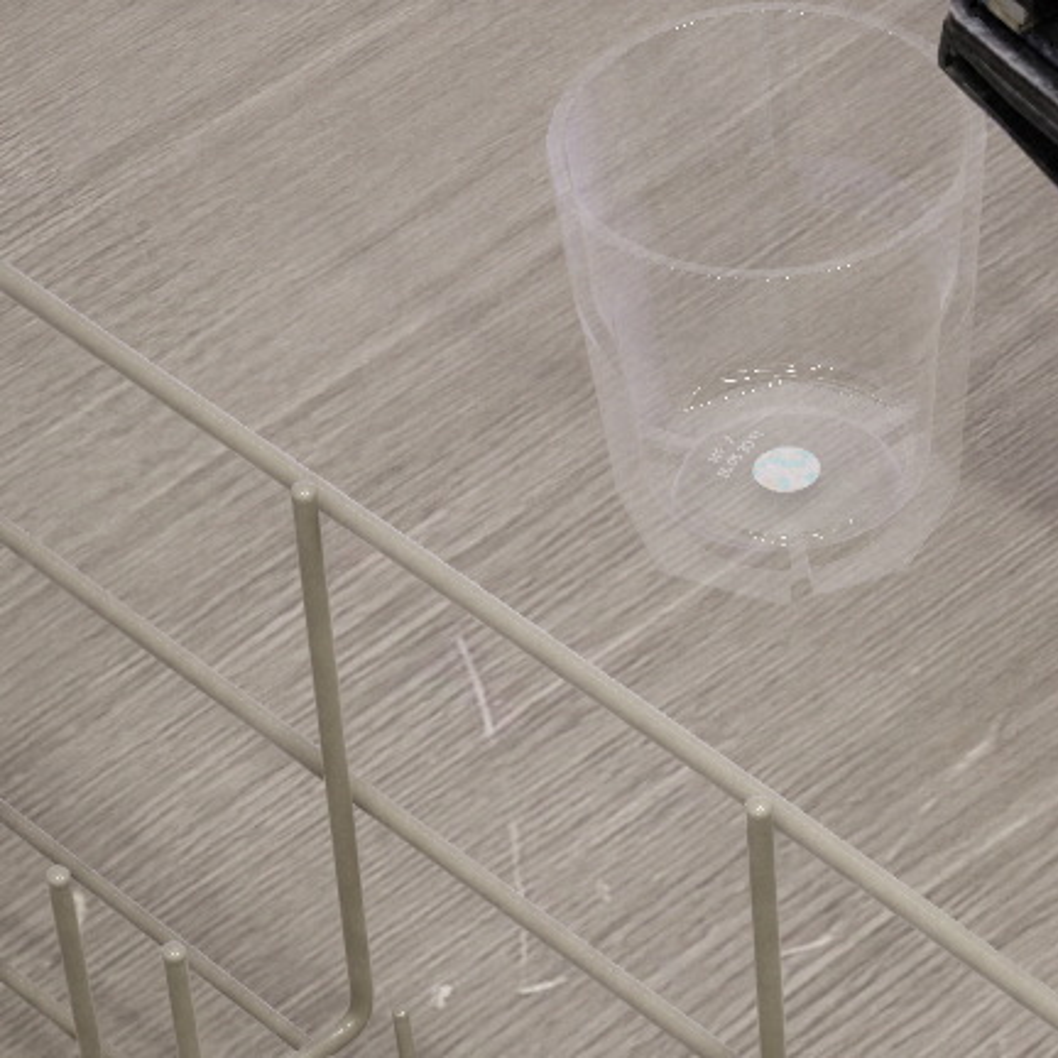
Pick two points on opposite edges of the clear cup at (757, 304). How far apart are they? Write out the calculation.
Physical size ≈ 7.6 cm
Opposite edges: (585, 339), (976, 260)
Size in pixels = √((976 - 585)² + (339 - 260)²) = 399 px
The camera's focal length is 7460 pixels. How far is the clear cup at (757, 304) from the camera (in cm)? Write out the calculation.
Depth = focal length · physical size / size in pixels = 7460 · 7.6 / 399 = 142.1 cm
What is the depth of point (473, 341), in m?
1.506
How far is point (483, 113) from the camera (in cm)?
156.0
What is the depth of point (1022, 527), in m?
1.459
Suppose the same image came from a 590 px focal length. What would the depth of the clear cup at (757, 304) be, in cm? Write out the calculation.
Depth = focal length · physical size / size in pixels = 590 · 7.6 / 399 = 11.2 cm
